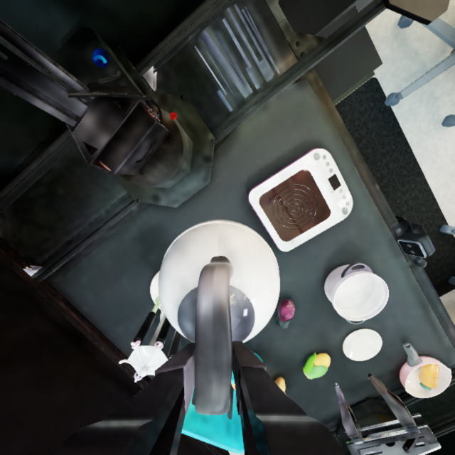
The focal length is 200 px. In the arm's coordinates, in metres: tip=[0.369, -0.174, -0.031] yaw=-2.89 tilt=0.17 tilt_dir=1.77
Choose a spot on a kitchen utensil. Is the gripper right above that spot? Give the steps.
Kitchen utensil: at (160, 338)
Where the gripper would land: (216, 339)
Error right in the picture ≈ -0.095 m
Error up in the picture ≈ -0.130 m
Picture right, in the arm's axes = (cos(yaw), sin(yaw)) = (cos(-2.89), sin(-2.89)) = (-0.969, -0.249)
Picture up, in the arm's axes = (-sin(yaw), cos(yaw)) = (0.249, -0.969)
Move = error right × picture right + error up × picture up = -0.095 × (-0.969, -0.249) + (-0.130) × (0.249, -0.969) = (0.060, 0.150) m
New position = tip + move = (0.369, -0.174) + (0.060, 0.150) = (0.429, -0.024) m
Length of the move = √(0.060² + 0.150²) = 0.162 m
Lined up (within 0.02 m)? 0.162 ≥ 0.02, so no
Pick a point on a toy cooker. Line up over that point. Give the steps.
Toy cooker: at (286, 213)
Where the gripper would land: (216, 339)
Error right in the picture ≈ 0.124 m
Error up in the picture ≈ 0.032 m
Picture right, in the arm's axes = (cos(yaw), sin(yaw)) = (cos(-2.89), sin(-2.89)) = (-0.969, -0.249)
Picture up, in the arm's axes = (-sin(yaw), cos(yaw)) = (0.249, -0.969)
Move = error right × picture right + error up × picture up = 0.124 × (-0.969, -0.249) + 0.032 × (0.249, -0.969) = (-0.112, -0.062) m
New position = tip + move = (0.369, -0.174) + (-0.112, -0.062) = (0.257, -0.236) m
Length of the move = √((-0.112)² + (-0.062)²) = 0.128 m
Already lined up (within 0.02 m)? 0.128 ≥ 0.02, so no
